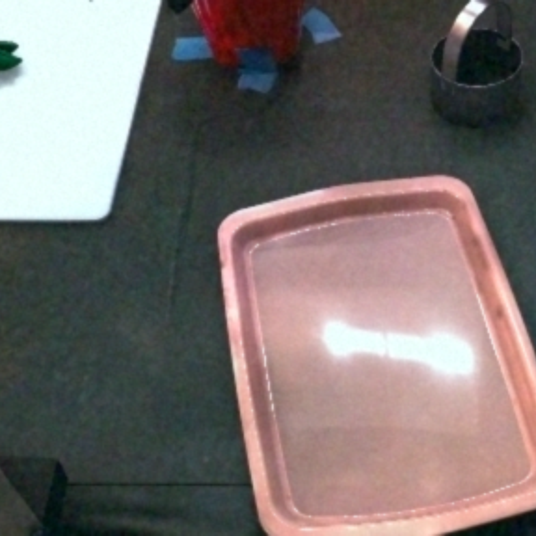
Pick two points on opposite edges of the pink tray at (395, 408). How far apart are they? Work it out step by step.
Real size ≈ 15.3 cm
Opposite edges: (236, 391), (526, 333)
Size in the image = sqrt((526 - 236)^2 + (391 - 333)^2) = 296 px
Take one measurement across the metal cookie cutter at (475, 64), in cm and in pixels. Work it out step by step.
Real size ≈ 5.6 cm
Opposite edges: (432, 64), (522, 64)
Size in the image = 522 - 432 = 90 px
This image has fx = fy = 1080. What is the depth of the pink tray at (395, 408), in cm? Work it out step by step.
Distance from the camera = focal length * real size / size in the image = 1080 * 15.3 / 296 = 55.8 cm
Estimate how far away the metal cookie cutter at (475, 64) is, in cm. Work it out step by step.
Distance from the camera = focal length * real size / size in the image = 1080 * 5.6 / 90 = 67.2 cm
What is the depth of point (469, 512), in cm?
50.2
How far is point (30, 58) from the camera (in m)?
0.778
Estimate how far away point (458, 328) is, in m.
0.580
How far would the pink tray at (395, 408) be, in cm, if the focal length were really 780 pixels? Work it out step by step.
Distance from the camera = focal length * real size / size in the image = 780 * 15.3 / 296 = 40.3 cm
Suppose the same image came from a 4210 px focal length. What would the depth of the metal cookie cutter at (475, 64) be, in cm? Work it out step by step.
Distance from the camera = focal length * real size / size in the image = 4210 * 5.6 / 90 = 262.0 cm
